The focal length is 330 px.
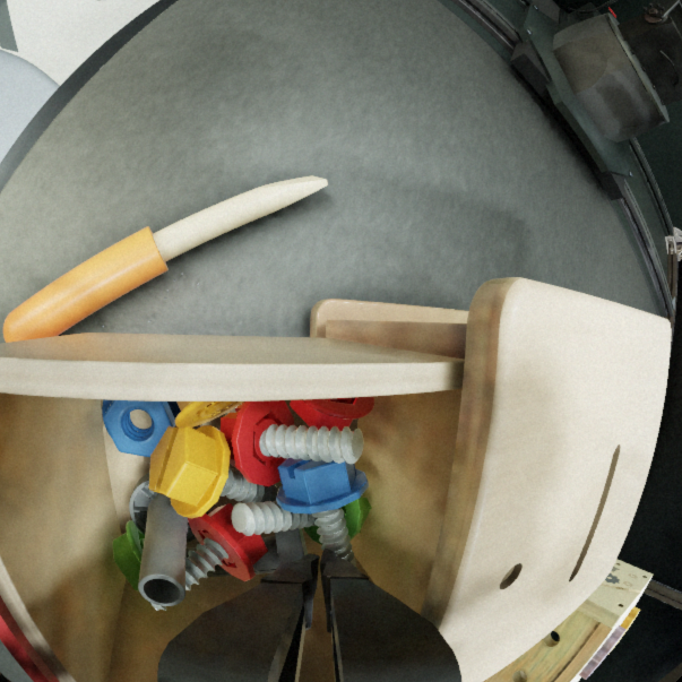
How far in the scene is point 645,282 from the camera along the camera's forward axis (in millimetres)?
330

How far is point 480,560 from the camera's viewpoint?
0.055 metres

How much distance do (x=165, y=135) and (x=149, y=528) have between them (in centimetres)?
16.1

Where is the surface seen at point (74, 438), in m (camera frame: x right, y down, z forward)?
(-0.082, 0.030, 0.077)

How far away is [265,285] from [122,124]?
106 millimetres

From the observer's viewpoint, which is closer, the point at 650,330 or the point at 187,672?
the point at 187,672

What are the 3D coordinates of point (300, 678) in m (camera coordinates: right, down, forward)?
(-0.012, 0.110, 0.069)

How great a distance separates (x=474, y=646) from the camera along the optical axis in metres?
0.063

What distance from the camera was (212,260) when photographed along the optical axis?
0.132 metres

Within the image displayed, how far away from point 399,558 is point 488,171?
8.90 inches

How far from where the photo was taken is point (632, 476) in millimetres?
96

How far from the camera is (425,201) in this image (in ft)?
0.563

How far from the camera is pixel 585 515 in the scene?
0.250 feet

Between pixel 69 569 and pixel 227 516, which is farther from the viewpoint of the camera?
pixel 227 516

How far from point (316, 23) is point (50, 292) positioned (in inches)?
8.01

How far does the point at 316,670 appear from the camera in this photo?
73mm

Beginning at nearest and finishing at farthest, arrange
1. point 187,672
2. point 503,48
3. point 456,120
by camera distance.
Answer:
point 187,672 < point 456,120 < point 503,48
